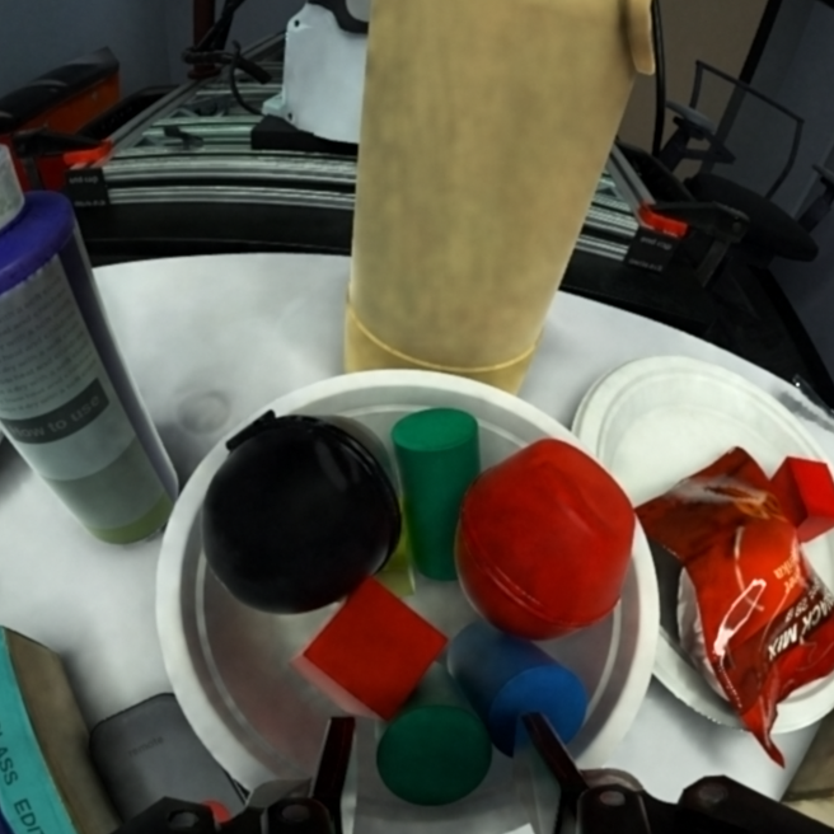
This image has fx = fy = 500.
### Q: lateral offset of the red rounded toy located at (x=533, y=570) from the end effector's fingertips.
Right 0.026 meters

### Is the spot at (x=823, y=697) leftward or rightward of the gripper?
Right

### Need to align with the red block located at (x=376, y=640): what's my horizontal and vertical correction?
Left 0.015 meters, then up 0.027 meters

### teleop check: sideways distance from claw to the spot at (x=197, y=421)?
Left 0.108 meters

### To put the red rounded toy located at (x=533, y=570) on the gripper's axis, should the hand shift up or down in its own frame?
Up

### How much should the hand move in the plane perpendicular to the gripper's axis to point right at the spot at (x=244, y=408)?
Left 0.085 meters, then up 0.101 meters

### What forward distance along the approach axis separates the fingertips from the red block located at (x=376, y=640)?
Approximately 0.009 meters

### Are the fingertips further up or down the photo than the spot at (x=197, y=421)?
Down

